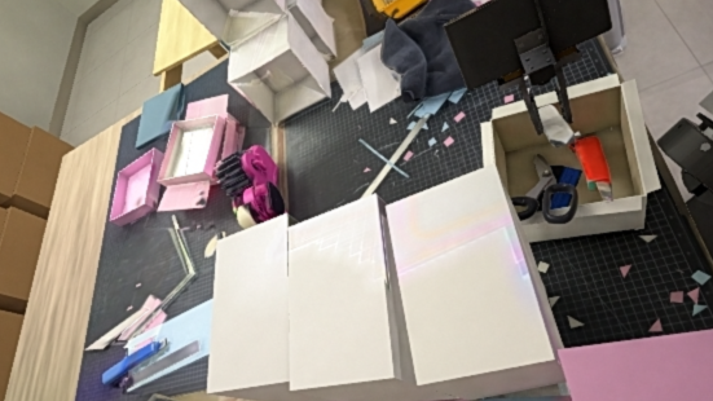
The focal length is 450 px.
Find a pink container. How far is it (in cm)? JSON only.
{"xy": [198, 166], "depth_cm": 107.5}
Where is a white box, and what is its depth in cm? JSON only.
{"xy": [469, 303], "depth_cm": 34.0}
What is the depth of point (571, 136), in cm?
43.8
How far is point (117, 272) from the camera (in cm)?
117.2
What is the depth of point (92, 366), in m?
1.083
